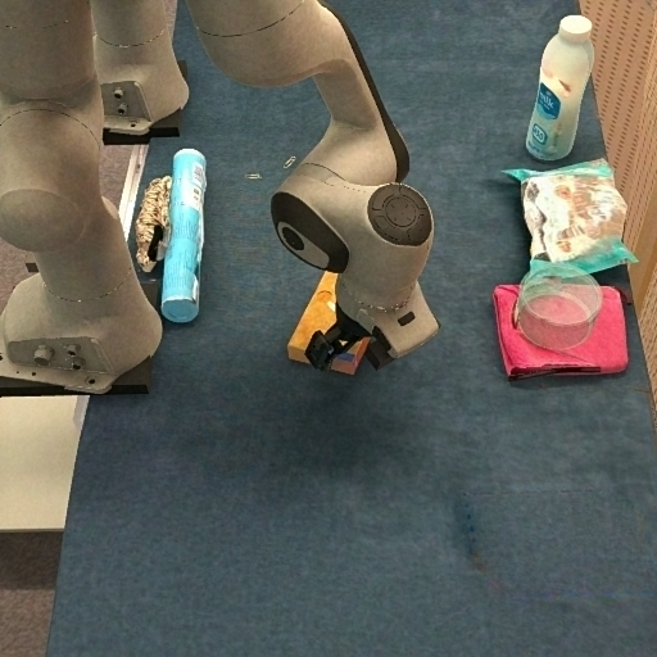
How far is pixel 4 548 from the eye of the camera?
1.986 metres

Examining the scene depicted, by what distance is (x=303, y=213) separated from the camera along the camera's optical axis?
1040 mm

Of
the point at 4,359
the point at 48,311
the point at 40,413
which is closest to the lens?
the point at 48,311

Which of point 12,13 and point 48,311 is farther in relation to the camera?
point 48,311

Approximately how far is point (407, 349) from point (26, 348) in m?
0.498

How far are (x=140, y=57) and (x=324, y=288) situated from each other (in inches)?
18.93

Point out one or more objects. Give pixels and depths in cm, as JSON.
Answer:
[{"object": "clear plastic jar", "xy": [554, 339], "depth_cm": 127.9}, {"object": "blue cylinder", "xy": [176, 268], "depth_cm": 136.1}]

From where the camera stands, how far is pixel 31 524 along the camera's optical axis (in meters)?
1.808

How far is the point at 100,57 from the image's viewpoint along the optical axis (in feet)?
5.035

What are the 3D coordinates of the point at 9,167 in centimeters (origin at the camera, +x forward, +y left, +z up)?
(98.7, 31.6, 16.0)

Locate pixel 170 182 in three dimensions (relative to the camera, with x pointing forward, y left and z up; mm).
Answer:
(1508, 240, 221)

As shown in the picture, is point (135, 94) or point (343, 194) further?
point (135, 94)

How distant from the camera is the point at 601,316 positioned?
52.51 inches

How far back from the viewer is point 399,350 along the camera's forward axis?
43.85 inches

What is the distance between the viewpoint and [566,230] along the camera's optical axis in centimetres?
140.4

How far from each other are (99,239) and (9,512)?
0.891 m

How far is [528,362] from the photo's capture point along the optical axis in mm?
1290

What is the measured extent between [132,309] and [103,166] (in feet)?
4.937
